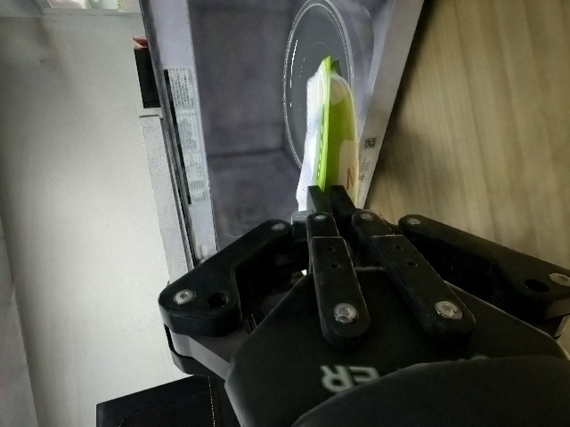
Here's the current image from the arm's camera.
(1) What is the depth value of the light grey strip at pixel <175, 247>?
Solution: The estimated depth of the light grey strip at pixel <175, 247> from the camera is 28.9 in.
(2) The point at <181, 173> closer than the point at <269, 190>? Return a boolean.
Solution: True
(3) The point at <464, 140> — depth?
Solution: The range from the camera to the point at <464, 140> is 10.7 in.
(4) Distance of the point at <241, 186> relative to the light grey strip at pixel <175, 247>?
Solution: The distance from the light grey strip at pixel <175, 247> to the point at <241, 186> is 12.5 in.
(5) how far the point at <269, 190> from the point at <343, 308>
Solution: The estimated distance from the point at <343, 308> to the point at <269, 190> is 17.7 in.
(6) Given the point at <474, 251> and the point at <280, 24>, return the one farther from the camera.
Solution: Of the point at <474, 251> and the point at <280, 24>, the more distant from the viewpoint is the point at <280, 24>.
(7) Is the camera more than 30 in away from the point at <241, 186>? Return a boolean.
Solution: False
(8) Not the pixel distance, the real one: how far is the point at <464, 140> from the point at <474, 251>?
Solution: In the real scene, the point at <464, 140> and the point at <474, 251> are separated by 8.3 in, point to point.
